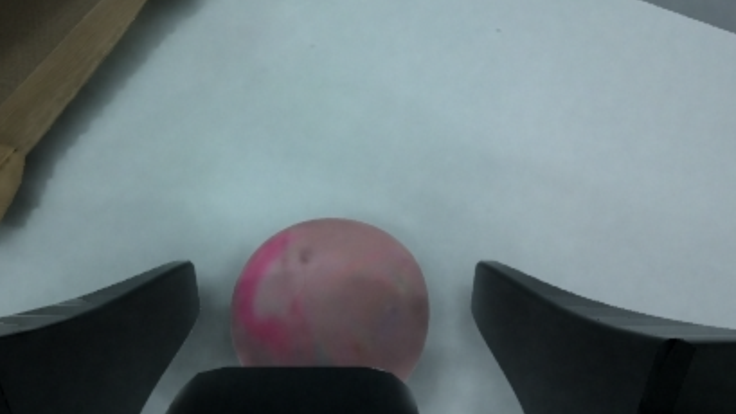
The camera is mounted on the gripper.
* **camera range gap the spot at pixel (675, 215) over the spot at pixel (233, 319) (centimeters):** 9
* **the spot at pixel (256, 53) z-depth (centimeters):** 21
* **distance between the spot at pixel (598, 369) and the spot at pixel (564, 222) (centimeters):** 12
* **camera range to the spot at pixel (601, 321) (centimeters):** 7
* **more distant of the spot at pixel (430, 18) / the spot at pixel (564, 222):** spot at pixel (430, 18)
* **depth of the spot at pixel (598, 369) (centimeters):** 7
